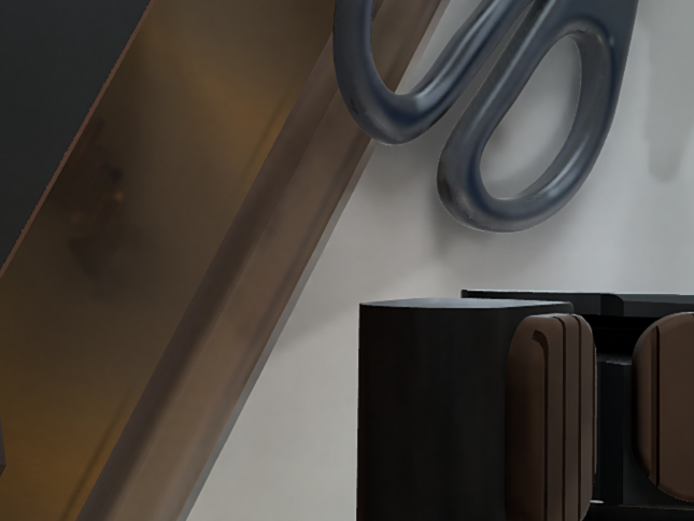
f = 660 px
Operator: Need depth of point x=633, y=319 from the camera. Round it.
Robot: 0.08 m
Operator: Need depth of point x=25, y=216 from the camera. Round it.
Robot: 0.48 m
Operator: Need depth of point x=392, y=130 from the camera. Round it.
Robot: 0.11 m
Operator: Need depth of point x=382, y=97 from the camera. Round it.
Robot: 0.10 m
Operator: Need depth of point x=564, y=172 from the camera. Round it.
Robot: 0.13 m
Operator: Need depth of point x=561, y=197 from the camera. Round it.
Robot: 0.13 m
